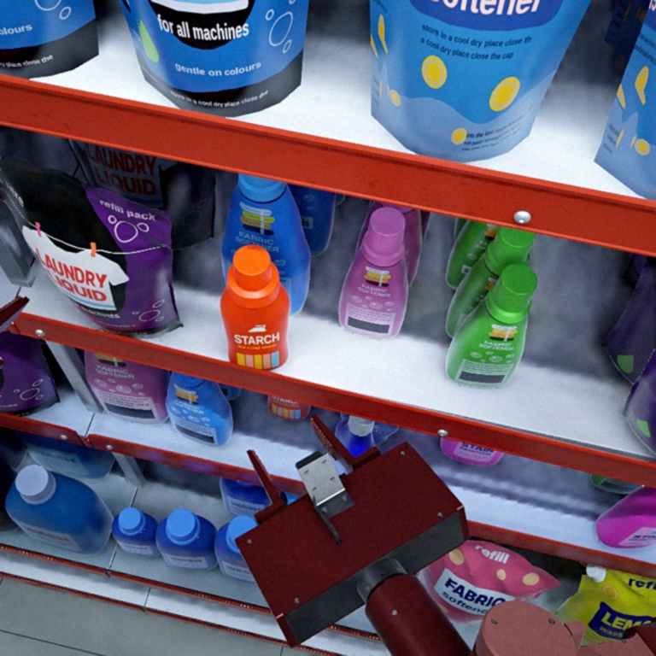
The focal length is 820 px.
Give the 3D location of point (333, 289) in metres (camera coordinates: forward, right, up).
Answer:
(0.817, 0.006, 0.039)

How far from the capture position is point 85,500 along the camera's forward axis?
119.8 centimetres

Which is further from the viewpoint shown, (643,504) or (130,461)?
(130,461)

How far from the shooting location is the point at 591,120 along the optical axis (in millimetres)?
499

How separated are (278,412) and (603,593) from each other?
51.1 cm

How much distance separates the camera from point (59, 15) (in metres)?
0.47

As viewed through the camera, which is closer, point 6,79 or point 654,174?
point 654,174

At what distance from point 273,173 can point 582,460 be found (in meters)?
0.42

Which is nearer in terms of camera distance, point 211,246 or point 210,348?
point 210,348

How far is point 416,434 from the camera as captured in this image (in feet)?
3.59

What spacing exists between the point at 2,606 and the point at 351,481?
1303mm

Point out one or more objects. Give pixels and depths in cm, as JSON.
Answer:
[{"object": "blue jug", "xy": [34, 489], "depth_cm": 112.0}, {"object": "orange bottle", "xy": [265, 303], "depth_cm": 65.4}]

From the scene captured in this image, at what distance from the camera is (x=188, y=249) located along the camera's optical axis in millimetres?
832

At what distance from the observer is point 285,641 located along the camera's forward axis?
1.59 meters

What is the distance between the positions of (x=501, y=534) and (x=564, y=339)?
1.129ft

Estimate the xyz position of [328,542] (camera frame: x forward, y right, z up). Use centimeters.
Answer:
(61.6, 0.0, -16.2)

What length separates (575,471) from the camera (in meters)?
1.08

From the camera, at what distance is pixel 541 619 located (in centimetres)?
47.4
